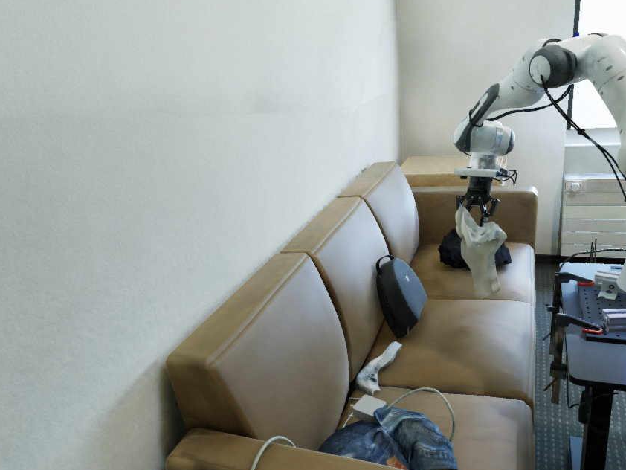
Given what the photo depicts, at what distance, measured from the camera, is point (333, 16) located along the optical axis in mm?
2097

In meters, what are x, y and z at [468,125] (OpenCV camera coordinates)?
(0.477, -0.336, 1.660)

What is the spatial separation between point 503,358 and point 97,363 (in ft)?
4.038

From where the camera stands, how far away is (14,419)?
81.4 centimetres

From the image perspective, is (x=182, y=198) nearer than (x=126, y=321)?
No

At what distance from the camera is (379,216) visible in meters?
2.157

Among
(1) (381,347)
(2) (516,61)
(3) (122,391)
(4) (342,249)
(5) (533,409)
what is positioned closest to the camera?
(3) (122,391)

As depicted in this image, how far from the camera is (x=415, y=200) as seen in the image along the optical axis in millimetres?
2664

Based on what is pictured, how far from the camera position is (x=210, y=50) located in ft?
4.248

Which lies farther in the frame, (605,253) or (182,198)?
(605,253)

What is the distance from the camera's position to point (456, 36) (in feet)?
9.848

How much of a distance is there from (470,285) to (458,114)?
4.377ft

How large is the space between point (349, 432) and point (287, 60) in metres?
1.137

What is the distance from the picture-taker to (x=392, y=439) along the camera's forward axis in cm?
129.6

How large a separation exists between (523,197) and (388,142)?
32.80 inches

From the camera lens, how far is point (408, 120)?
3.258 meters

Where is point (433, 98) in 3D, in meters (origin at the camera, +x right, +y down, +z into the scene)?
(0.706, -0.799, 3.162)
